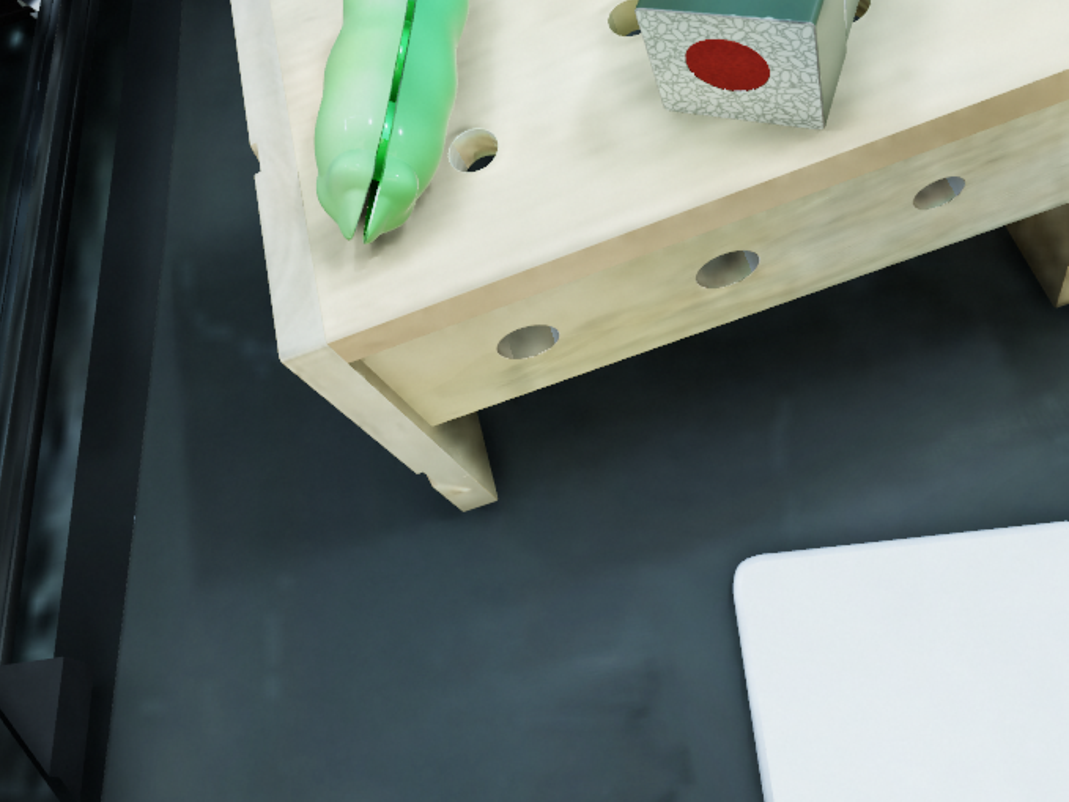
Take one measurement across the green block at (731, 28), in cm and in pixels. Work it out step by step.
Physical size ≈ 4.5 cm
Endpoints: (639, 24), (845, 34)
Size in pixels = sqrt((845 - 639)^2 + (34 - 24)^2) = 206 px
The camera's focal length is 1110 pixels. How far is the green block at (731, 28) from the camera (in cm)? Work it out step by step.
Distance from the camera = focal length * physical size / size in pixels = 1110 * 4.5 / 206 = 24.2 cm
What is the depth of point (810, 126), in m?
0.241
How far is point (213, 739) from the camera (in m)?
0.352
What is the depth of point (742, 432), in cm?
34.5
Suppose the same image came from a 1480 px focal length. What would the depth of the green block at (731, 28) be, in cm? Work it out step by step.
Distance from the camera = focal length * physical size / size in pixels = 1480 * 4.5 / 206 = 32.3 cm
